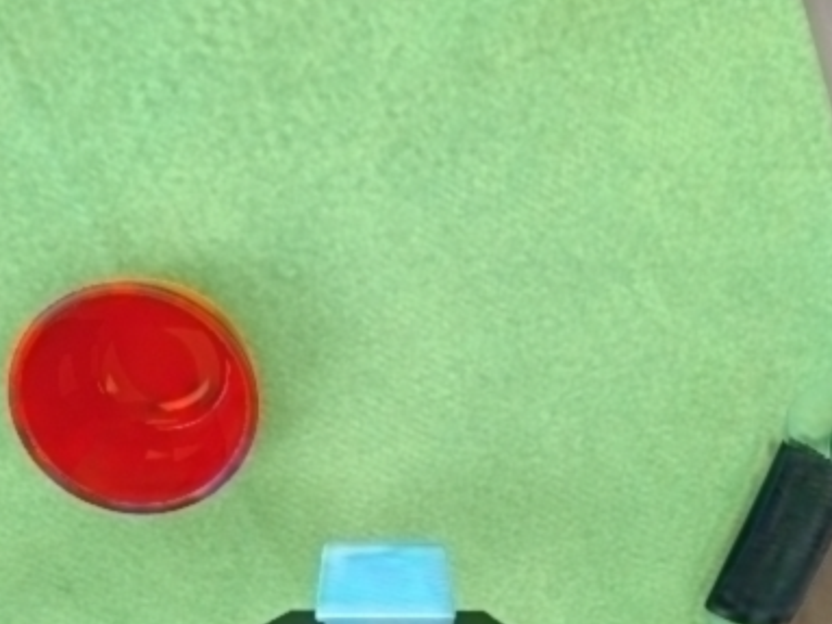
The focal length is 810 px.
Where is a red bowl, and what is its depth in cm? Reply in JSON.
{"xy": [150, 357], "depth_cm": 17.8}
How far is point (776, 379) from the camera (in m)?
0.185
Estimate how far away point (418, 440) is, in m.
0.188
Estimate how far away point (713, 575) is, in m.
0.199
